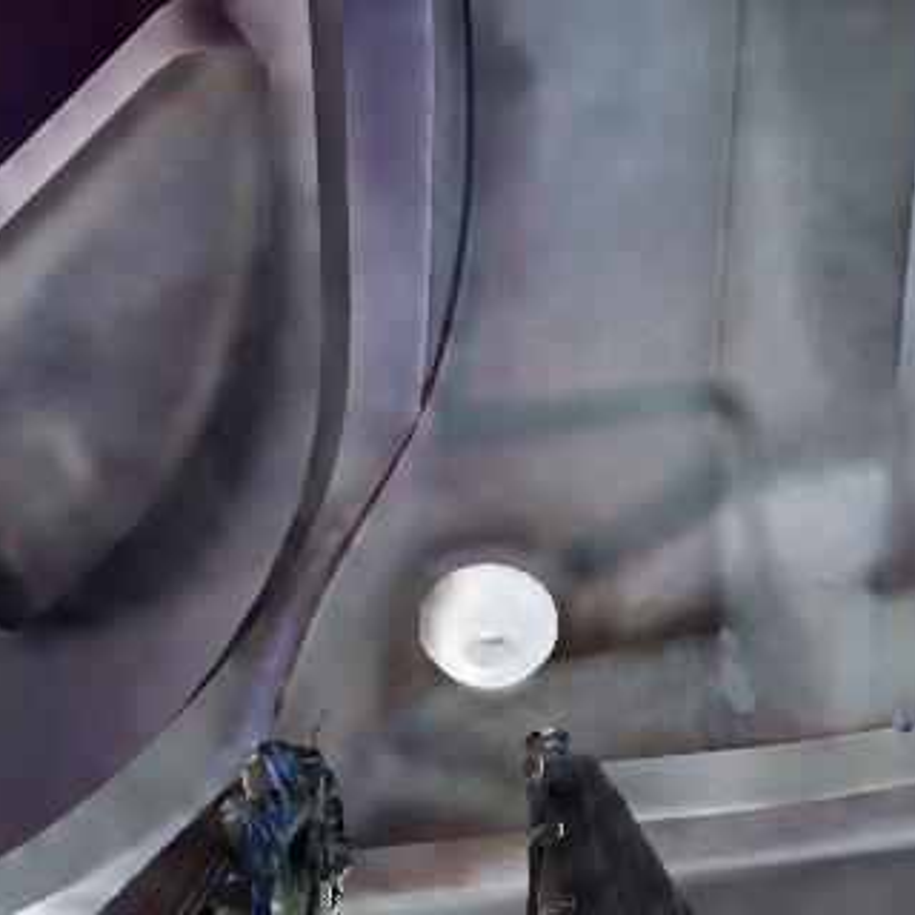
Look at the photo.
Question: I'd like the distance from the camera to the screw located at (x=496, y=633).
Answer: approx. 0.104 m

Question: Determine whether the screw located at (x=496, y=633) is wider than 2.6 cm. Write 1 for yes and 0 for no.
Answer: 0

